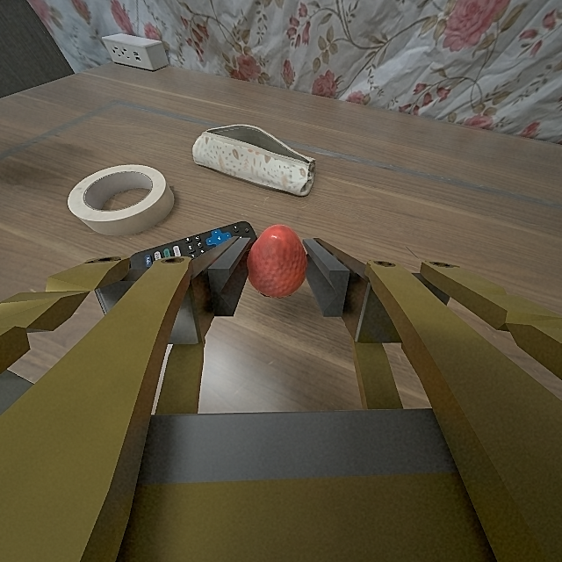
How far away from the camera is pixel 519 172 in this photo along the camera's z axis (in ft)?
1.136

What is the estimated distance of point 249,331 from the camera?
182mm

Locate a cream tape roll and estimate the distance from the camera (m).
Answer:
(136, 216), 0.219 m

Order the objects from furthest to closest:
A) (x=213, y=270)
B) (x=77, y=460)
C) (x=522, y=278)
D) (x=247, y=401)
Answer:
(x=522, y=278) → (x=247, y=401) → (x=213, y=270) → (x=77, y=460)

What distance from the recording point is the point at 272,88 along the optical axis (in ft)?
1.618

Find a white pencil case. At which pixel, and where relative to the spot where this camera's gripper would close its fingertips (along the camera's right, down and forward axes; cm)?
[231, 154], offset (-7.2, -17.1, 14.2)

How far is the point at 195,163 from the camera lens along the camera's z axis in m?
0.313

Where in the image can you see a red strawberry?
(284,270)

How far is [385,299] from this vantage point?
0.039 meters

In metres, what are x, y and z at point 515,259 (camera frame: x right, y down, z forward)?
(0.315, -0.029, 0.243)

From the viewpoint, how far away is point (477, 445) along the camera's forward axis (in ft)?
0.044

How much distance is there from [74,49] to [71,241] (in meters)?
0.787

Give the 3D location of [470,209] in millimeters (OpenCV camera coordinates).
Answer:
(301, -114, 288)

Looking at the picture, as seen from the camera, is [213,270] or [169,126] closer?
[213,270]

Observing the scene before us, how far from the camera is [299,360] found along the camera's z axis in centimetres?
17.1

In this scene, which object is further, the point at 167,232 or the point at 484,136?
the point at 484,136

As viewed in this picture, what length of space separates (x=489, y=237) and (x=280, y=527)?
0.397 metres

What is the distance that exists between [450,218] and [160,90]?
2.293 ft

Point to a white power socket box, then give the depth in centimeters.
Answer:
(142, 47), 47.4 centimeters

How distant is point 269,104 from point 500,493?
2.029 ft

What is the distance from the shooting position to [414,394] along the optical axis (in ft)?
0.532
